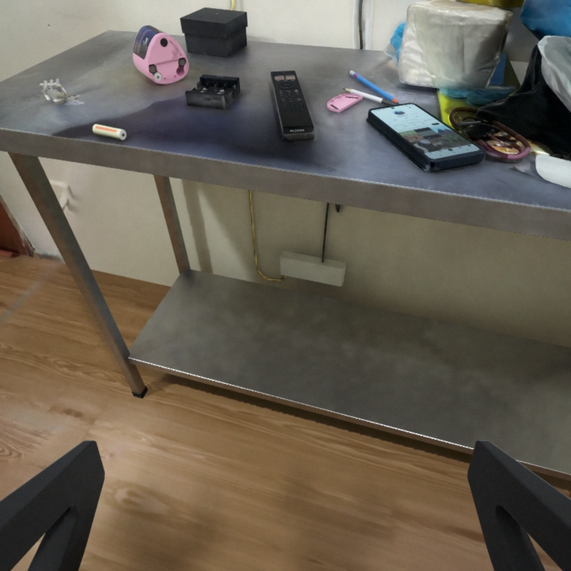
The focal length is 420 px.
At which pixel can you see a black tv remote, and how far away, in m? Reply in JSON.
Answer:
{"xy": [289, 84], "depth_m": 0.697}

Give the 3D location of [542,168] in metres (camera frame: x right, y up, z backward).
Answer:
(0.316, 0.144, -0.514)

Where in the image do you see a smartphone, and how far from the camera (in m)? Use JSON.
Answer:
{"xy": [453, 150], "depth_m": 0.529}

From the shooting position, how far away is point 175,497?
1.12 metres

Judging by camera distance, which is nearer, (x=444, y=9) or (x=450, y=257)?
(x=444, y=9)

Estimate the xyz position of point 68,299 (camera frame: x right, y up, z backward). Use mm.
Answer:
(-847, -54, -1635)

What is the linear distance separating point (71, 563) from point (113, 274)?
69.49 inches

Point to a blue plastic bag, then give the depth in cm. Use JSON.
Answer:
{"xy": [494, 85], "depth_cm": 68.6}

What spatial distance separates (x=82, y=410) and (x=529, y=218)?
130.9 cm

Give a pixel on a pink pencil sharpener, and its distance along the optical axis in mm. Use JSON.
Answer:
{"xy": [163, 53], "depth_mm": 718}

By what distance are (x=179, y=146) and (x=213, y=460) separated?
0.92 meters

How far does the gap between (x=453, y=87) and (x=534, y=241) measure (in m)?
0.58

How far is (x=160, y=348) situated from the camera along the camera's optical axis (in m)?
1.22

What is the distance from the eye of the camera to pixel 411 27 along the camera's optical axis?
25.48 inches

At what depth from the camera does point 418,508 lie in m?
1.09

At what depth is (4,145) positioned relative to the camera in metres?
0.65

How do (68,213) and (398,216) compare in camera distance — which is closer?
(398,216)

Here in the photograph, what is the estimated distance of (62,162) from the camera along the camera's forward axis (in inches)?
54.21

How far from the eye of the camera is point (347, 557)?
40.01 inches

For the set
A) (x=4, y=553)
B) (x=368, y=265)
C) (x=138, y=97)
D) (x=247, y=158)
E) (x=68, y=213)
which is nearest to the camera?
(x=4, y=553)

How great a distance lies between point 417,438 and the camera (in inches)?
40.81
